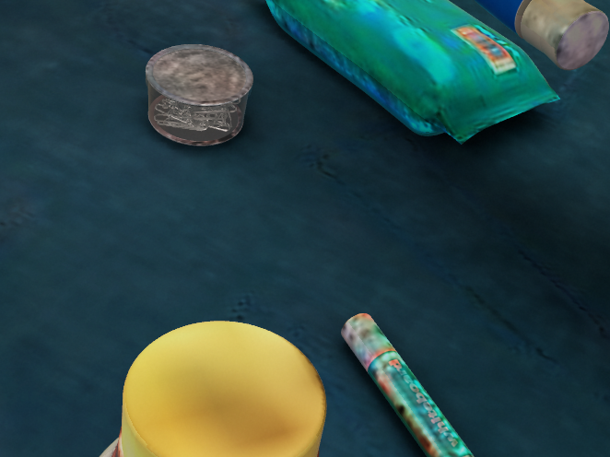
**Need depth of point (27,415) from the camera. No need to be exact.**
0.46 meters.

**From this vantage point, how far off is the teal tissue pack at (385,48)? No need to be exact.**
0.65 meters.

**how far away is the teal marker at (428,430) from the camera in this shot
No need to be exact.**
0.46 meters.

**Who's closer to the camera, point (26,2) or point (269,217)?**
Point (269,217).

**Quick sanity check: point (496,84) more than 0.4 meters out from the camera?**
Yes.

